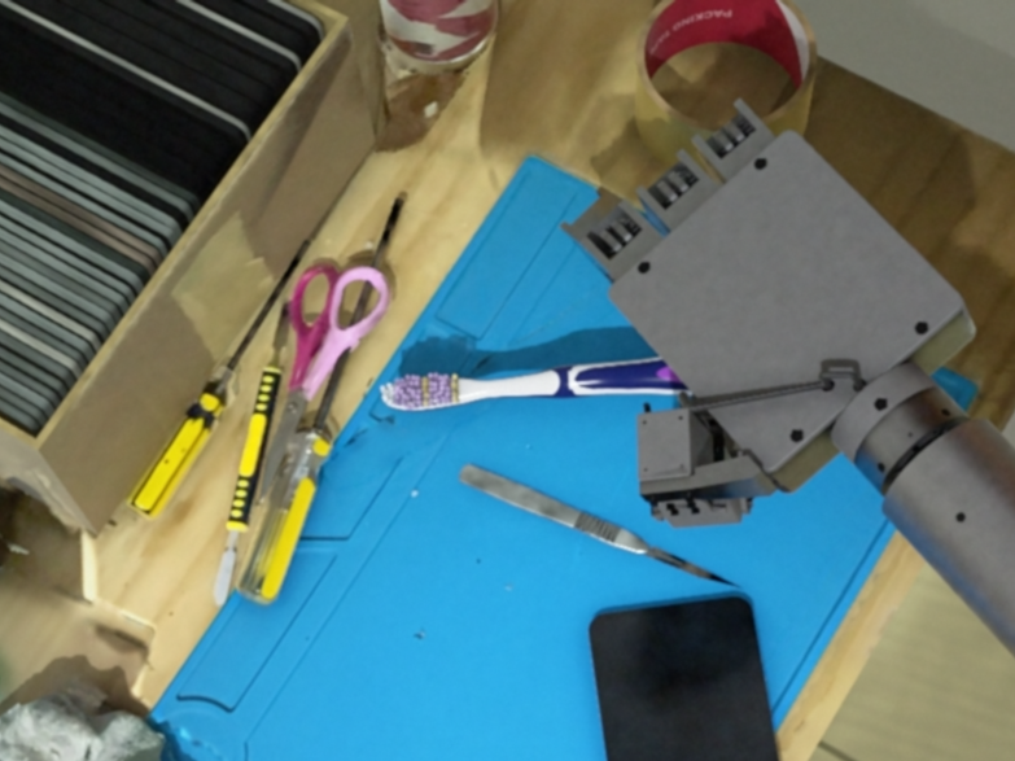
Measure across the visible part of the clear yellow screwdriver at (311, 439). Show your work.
Physical size: about 12.8 cm
Endpoints: (252, 600), (346, 347)
Size in the image = sqrt((346 - 252)^2 + (600 - 347)^2) = 270 px
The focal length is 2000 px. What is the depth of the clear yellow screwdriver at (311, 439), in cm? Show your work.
Distance = focal length * physical size / size in the image = 2000 * 12.8 / 270 = 94.8 cm
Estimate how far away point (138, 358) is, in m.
0.85
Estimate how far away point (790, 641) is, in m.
0.86
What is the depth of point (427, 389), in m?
0.87
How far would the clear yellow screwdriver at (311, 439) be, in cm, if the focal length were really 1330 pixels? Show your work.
Distance = focal length * physical size / size in the image = 1330 * 12.8 / 270 = 63.1 cm
